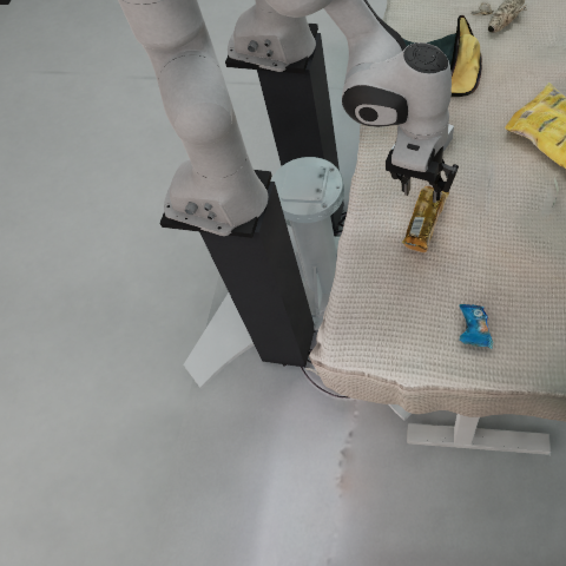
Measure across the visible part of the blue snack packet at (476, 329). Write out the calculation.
True size: about 7.7 cm
Edge pixels: (476, 305), (476, 346)
Size in pixels = 346 - 305 = 41 px
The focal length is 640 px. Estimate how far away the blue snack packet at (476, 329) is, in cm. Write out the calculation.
Distance = focal length * true size / size in pixels = 640 * 7.7 / 41 = 120.2 cm
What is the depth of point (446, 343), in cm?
121.5
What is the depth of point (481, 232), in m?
1.339
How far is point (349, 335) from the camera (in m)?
1.232
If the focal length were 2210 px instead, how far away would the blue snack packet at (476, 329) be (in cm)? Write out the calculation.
Distance = focal length * true size / size in pixels = 2210 * 7.7 / 41 = 415.0 cm
